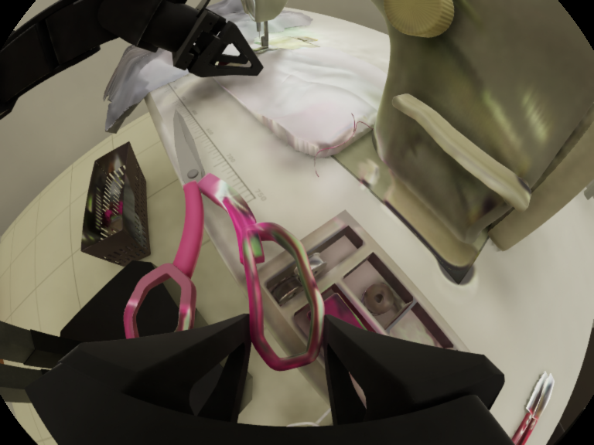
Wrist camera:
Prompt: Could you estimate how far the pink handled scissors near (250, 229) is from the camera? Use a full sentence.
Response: In this image, the depth of the pink handled scissors near (250, 229) is roughly 118 mm.

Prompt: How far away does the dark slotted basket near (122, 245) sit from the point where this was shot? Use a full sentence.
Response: As far as I can tell, the dark slotted basket near (122, 245) is 766 mm from the camera.

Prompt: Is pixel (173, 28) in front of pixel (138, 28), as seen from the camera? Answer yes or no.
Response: no

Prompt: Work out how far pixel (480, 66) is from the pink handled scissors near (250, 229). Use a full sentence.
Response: The straight-line distance between pixel (480, 66) and the pink handled scissors near (250, 229) is 164 mm.

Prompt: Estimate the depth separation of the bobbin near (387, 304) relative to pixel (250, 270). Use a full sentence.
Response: The bobbin near (387, 304) is more remote from the camera than pixel (250, 270) by 33 mm.

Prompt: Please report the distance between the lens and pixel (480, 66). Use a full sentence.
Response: As far as I can tell, pixel (480, 66) is 86 mm from the camera.

